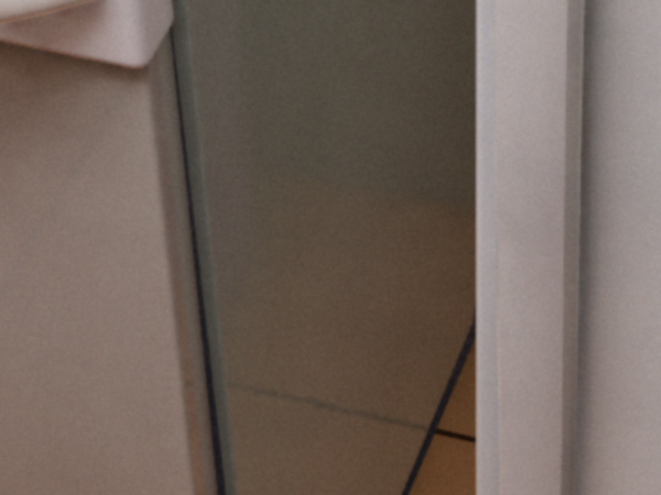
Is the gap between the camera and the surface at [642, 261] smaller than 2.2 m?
Yep
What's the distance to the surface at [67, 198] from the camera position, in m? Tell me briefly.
Looks like 1.5 m.
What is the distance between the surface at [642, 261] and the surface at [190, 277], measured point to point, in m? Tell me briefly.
I'd say 0.4 m.
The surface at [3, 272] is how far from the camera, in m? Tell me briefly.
The depth is 1.5 m.
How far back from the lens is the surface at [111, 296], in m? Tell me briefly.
About 1.5 m.
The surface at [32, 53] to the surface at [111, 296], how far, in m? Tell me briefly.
approx 0.2 m
